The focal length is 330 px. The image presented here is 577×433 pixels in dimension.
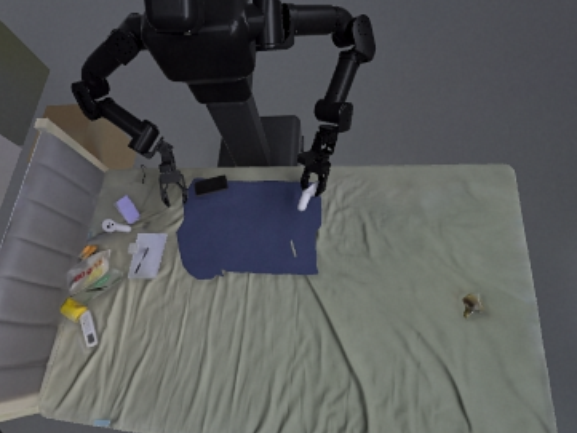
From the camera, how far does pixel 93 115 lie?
1.232 meters

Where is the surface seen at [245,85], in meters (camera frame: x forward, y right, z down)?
(1.243, -0.161, -0.484)

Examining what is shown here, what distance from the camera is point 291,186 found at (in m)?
1.543

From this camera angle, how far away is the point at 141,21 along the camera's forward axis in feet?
3.379

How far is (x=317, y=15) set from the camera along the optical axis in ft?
3.487

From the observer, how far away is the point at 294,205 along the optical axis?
1506 mm

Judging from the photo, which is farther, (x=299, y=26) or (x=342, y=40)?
(x=342, y=40)

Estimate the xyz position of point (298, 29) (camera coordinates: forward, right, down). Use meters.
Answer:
(1.058, 0.028, -0.576)

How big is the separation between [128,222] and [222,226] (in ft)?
1.580

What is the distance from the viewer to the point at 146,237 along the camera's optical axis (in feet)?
5.002

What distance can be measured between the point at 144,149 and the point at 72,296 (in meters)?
0.795

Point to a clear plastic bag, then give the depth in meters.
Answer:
(82, 296), 1.454 meters

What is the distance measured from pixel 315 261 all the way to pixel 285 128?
895mm

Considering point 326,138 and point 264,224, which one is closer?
point 326,138

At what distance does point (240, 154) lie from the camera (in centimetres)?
168.2

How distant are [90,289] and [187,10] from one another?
1234 mm

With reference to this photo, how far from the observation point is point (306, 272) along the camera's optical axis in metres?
1.387

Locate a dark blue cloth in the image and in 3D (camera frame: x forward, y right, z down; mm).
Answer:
(243, 211), at (1528, -207, -22)

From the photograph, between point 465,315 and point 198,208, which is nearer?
point 465,315

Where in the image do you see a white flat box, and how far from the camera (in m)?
(151,256), 1.487 m
